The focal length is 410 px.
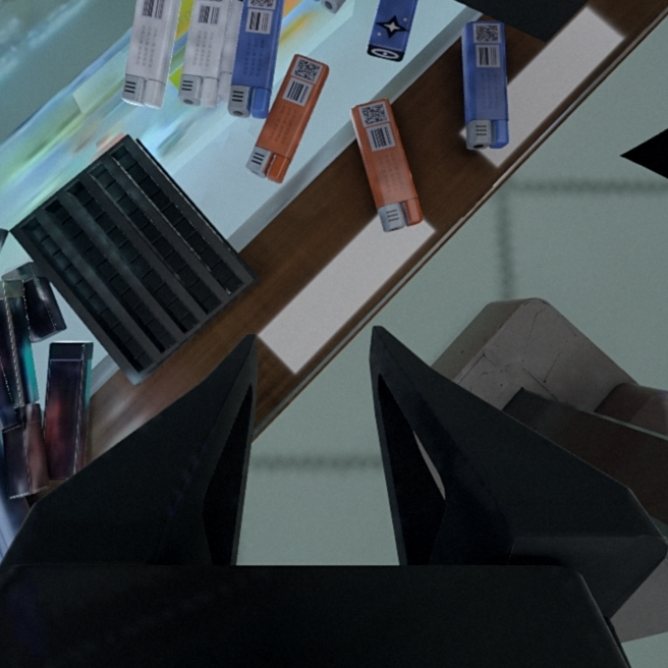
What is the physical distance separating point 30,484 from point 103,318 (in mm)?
94

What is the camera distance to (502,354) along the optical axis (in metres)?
0.999

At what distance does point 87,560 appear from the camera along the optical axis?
0.168 ft

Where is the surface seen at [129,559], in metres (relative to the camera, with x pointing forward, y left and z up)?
(0.052, 0.024, -0.026)

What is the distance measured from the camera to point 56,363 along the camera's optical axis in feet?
0.776

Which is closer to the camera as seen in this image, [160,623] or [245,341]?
[160,623]

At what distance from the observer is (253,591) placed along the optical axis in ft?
0.167

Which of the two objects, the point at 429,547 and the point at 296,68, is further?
the point at 296,68

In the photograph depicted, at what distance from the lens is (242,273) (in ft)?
0.787

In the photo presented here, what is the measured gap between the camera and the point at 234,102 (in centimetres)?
22.3

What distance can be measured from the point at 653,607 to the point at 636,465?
0.378 meters

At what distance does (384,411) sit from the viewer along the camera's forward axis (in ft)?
0.384

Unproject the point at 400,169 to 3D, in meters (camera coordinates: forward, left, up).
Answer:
(0.245, -0.041, 0.103)

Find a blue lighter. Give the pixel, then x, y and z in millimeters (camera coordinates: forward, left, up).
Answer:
[486, 76], at (246, -97, 164)

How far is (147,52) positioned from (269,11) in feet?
0.263

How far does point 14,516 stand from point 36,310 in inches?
4.47

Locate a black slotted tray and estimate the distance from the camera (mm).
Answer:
(185, 274), 248 mm

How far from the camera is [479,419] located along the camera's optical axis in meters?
0.076

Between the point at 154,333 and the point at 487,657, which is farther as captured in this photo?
the point at 154,333
